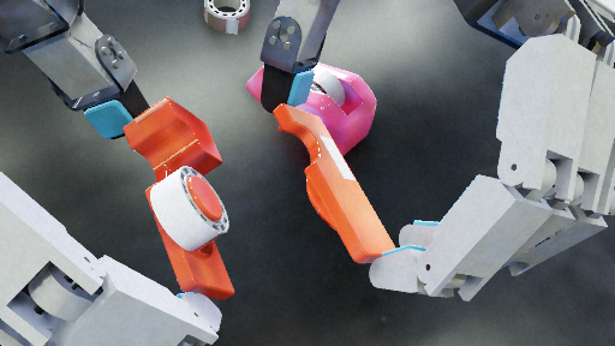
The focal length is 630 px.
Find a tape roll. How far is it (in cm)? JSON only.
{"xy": [242, 11], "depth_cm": 55.9}
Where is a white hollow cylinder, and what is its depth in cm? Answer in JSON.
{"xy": [185, 212], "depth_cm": 26.5}
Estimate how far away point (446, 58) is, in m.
0.587
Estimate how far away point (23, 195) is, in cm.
20.0
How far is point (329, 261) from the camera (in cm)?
45.9
